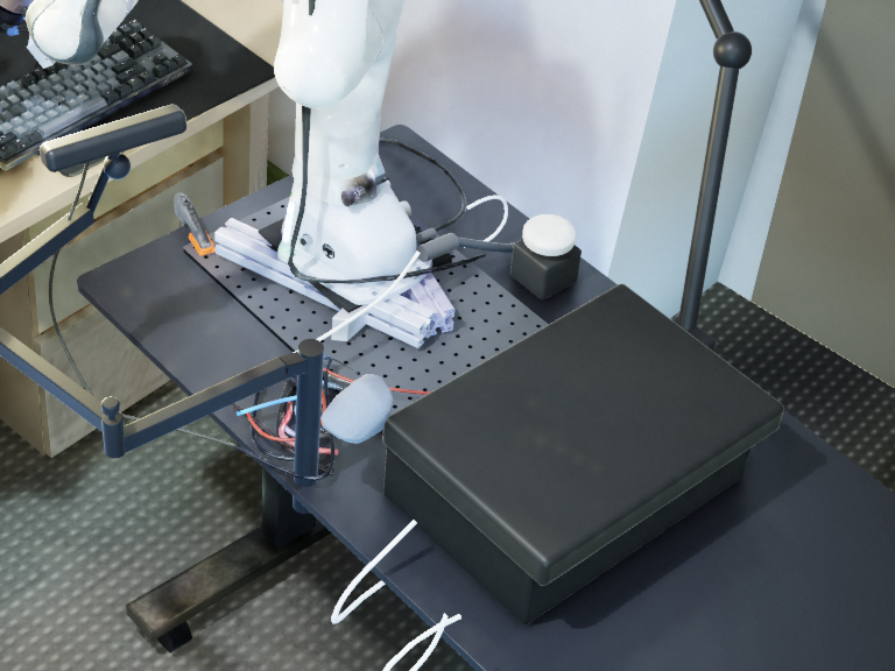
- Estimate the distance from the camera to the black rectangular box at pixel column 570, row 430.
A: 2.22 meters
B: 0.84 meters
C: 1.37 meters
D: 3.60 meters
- A
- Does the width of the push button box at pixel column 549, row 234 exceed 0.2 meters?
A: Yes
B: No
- B
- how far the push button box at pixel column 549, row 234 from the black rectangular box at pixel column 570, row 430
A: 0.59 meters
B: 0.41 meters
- B
